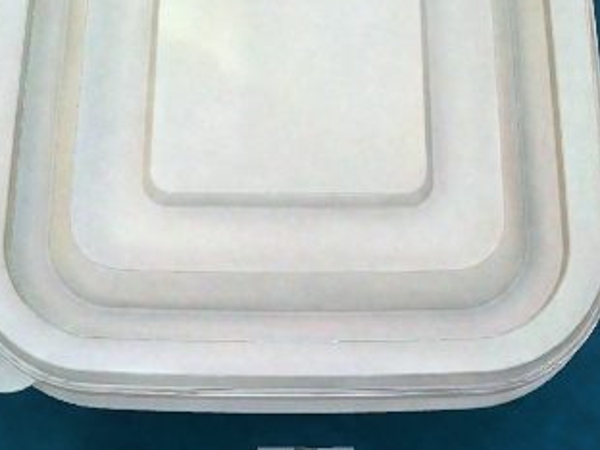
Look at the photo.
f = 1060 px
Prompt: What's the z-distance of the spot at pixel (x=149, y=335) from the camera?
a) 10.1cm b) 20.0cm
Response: b

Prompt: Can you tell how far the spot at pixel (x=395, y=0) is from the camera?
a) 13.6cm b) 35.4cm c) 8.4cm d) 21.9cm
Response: d

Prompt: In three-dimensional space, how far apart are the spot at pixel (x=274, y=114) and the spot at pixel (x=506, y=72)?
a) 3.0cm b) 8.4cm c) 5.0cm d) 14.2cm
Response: c

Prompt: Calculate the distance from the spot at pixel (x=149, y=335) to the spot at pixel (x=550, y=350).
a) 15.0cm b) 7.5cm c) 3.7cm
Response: b

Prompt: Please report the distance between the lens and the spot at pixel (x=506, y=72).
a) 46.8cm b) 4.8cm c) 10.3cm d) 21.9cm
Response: d

